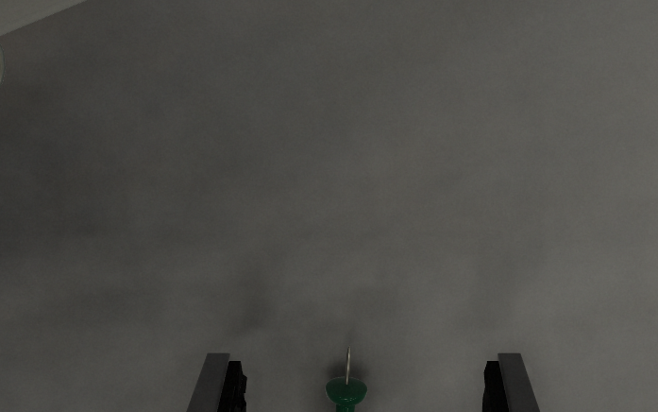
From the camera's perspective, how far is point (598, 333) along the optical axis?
0.641 ft

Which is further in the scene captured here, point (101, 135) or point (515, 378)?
point (101, 135)

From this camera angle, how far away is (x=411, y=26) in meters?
0.183

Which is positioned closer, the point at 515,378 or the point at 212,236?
the point at 515,378

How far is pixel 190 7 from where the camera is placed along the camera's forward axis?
184 mm

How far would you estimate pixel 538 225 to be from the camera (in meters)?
0.191

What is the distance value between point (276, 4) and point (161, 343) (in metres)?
0.076

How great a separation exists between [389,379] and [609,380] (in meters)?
0.048

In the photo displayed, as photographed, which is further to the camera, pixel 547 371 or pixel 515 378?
pixel 547 371

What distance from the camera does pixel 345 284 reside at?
196 mm

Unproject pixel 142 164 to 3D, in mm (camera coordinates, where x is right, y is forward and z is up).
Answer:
(-38, 192, 8)

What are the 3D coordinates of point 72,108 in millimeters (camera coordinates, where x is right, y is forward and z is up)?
(-52, 190, 20)

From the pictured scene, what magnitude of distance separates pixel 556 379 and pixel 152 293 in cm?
8.9

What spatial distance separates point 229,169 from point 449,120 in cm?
4.6

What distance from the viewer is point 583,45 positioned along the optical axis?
182mm

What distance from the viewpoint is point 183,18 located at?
7.28 inches

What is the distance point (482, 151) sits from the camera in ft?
0.616
